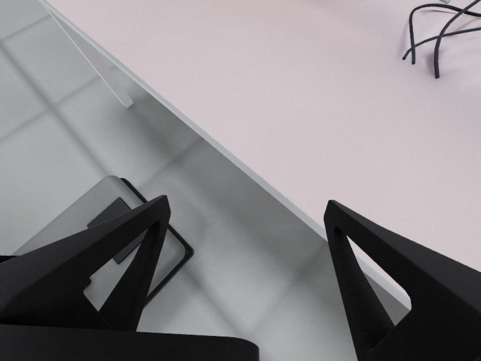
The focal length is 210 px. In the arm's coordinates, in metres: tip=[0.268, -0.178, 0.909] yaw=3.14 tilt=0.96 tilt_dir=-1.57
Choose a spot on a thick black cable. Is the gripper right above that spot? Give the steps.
Thick black cable: at (435, 53)
Where the gripper would land: (246, 251)
Error right in the image ≈ 0.240 m
Error up in the image ≈ 0.229 m
Image right, in the arm's axes = (cos(yaw), sin(yaw)) = (cos(3.14), sin(3.14)) = (-1.000, 0.002)
Image up, in the arm's axes = (-sin(yaw), cos(yaw)) = (-0.002, -1.000)
Move = error right × image right + error up × image up = 0.240 × (-1.000, 0.002) + 0.229 × (-0.002, -1.000) = (-0.240, -0.229) m
New position = tip + move = (0.268, -0.178) + (-0.240, -0.229) = (0.028, -0.407) m
Distance to move = √((-0.240)² + (-0.229)²) = 0.332 m
Lined up (within 0.02 m)? 0.332 ≥ 0.02, so no
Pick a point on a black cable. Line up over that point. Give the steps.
Black cable: at (433, 5)
Where the gripper would land: (246, 251)
Error right in the image ≈ 0.272 m
Error up in the image ≈ 0.339 m
Image right, in the arm's axes = (cos(yaw), sin(yaw)) = (cos(3.14), sin(3.14)) = (-1.000, 0.002)
Image up, in the arm's axes = (-sin(yaw), cos(yaw)) = (-0.002, -1.000)
Move = error right × image right + error up × image up = 0.272 × (-1.000, 0.002) + 0.339 × (-0.002, -1.000) = (-0.273, -0.338) m
New position = tip + move = (0.268, -0.178) + (-0.273, -0.338) = (-0.005, -0.516) m
Distance to move = √((-0.273)² + (-0.338)²) = 0.434 m
Lined up before moving (within 0.02 m)? 0.434 ≥ 0.02, so no
